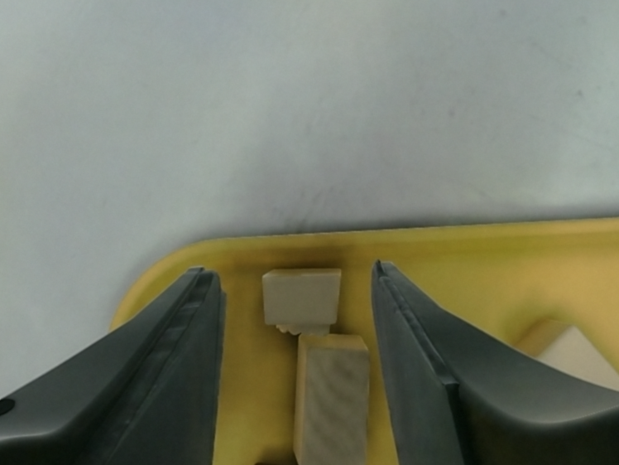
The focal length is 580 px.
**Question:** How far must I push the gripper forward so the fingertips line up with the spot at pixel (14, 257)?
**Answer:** 28 millimetres

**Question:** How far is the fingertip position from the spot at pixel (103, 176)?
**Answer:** 79 millimetres

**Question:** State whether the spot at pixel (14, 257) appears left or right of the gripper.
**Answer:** left

